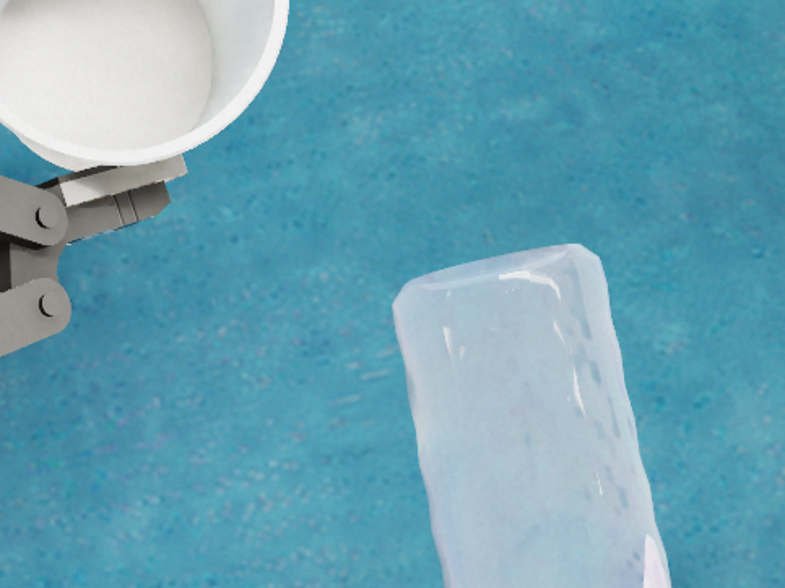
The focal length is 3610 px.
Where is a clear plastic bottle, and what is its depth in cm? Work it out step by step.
Position in the image: (494, 346)
Endpoints: (422, 474), (635, 426)
Apparent size = sqrt((635 - 422)^2 + (474 - 426)^2) = 218 px
Physical size ≈ 5.5 cm
Depth = focal length * physical size / apparent size = 3610 * 5.5 / 218 = 91.1 cm
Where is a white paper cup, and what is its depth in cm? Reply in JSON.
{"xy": [163, 41], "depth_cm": 84.7}
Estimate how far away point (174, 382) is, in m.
0.949
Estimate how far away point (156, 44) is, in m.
0.847
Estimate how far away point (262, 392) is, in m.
0.950
